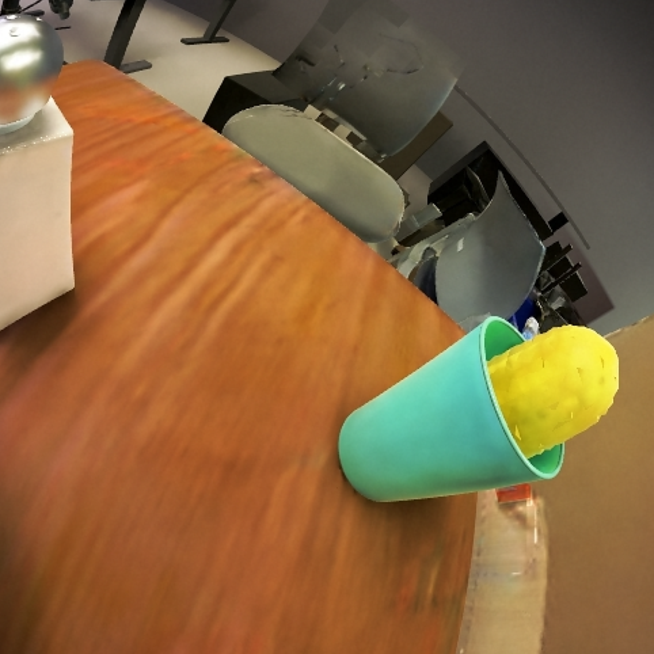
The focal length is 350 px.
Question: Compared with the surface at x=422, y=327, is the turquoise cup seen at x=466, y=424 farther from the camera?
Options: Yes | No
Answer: No

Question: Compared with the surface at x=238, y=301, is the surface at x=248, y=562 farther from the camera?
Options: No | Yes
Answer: No

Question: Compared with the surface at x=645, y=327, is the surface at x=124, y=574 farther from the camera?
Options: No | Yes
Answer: No

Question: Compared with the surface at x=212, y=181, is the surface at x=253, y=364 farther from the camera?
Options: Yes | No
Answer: No

